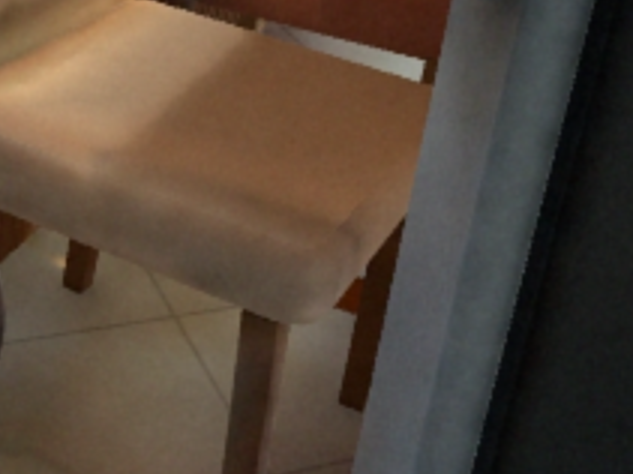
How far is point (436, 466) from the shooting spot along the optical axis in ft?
1.36

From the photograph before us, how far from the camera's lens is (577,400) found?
0.40 m

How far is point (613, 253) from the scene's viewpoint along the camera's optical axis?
1.225 ft

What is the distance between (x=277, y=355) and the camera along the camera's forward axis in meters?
0.92

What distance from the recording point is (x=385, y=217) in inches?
37.90

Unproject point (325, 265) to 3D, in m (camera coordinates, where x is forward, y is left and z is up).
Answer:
(0.857, -0.006, -0.023)

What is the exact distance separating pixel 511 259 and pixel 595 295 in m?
0.03

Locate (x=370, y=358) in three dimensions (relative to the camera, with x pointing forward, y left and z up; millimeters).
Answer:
(1382, -69, -159)

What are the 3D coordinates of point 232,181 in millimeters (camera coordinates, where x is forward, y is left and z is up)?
(931, 76, 50)

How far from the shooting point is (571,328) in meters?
0.38

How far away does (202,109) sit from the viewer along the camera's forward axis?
104.4cm

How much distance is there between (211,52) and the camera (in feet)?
3.84

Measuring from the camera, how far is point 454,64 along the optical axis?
1.439 ft

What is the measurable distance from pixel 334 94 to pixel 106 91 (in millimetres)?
246

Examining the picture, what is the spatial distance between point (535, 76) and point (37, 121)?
694mm

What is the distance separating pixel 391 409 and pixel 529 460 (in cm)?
8.3
